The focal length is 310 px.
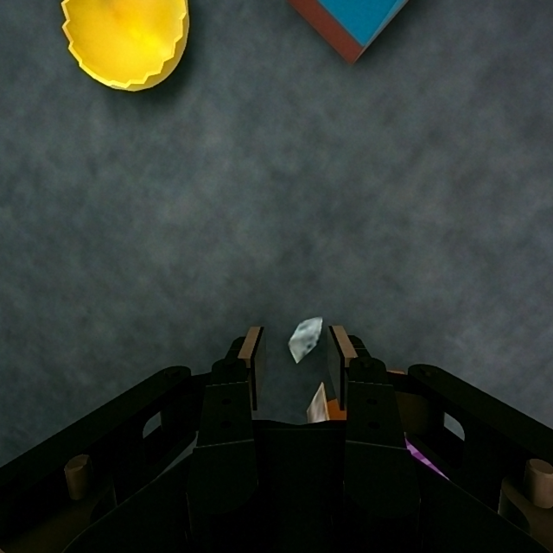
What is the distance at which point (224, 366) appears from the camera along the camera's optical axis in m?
0.108

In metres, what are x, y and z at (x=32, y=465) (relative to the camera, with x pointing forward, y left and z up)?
(0.068, 0.053, -0.041)

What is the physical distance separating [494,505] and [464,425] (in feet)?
0.060

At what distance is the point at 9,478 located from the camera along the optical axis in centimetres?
6.2

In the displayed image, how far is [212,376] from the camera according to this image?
103 mm

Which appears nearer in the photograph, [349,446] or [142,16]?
[349,446]

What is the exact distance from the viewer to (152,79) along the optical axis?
121mm

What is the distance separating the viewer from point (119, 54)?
0.441 ft

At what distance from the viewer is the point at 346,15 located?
0.378 ft

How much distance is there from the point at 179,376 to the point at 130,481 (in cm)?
3.0

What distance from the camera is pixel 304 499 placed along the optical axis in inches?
2.29

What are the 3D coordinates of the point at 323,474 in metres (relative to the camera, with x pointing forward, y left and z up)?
(0.064, -0.010, -0.041)

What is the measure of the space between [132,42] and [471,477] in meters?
0.200

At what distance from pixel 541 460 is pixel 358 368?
4.9cm

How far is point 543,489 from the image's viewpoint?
0.201 ft

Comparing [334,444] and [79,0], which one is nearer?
[334,444]

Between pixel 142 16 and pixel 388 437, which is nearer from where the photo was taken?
pixel 388 437

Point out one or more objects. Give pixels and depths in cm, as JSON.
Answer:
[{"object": "small silvery grey scrap", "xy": [298, 344], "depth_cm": 15.9}]
